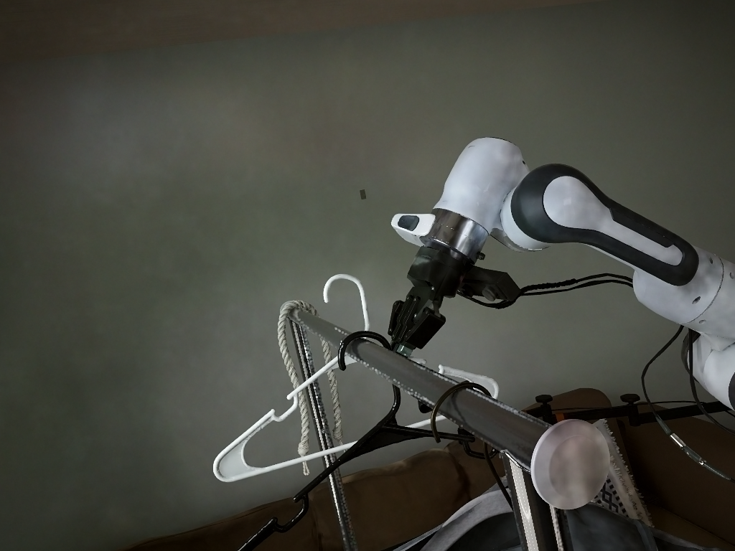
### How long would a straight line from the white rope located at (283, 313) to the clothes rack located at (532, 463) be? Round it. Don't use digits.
seventy-one centimetres

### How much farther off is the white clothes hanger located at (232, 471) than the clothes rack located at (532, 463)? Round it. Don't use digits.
forty-eight centimetres

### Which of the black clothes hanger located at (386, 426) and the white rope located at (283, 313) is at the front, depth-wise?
the black clothes hanger

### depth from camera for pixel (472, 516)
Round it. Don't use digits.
thirty-eight centimetres

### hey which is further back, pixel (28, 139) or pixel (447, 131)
pixel (447, 131)

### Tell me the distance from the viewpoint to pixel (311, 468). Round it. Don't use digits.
two hundred twenty-six centimetres

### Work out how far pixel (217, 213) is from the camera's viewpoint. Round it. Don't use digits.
two hundred thirteen centimetres

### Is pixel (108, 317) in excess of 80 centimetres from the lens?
yes

